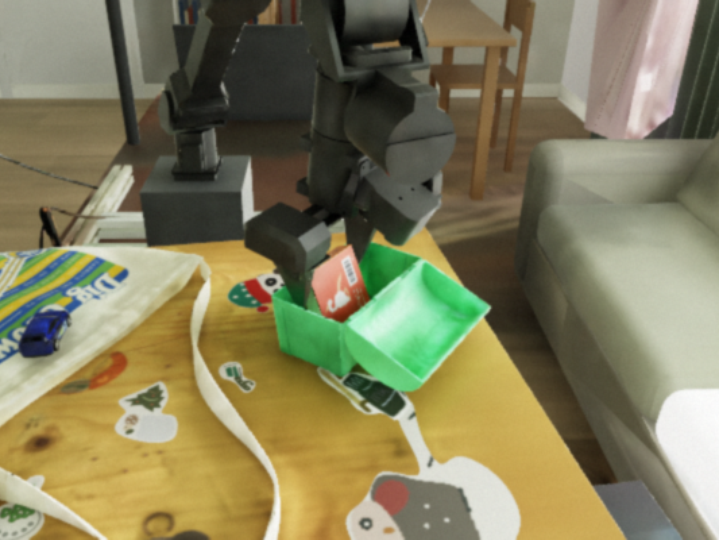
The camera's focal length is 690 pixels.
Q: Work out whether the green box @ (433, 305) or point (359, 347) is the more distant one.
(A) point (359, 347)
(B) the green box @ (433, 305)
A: B
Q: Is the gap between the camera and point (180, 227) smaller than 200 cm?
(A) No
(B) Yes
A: B
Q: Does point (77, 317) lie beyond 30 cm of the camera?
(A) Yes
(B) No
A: A
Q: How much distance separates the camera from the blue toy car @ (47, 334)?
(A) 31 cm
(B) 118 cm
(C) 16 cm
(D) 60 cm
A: D
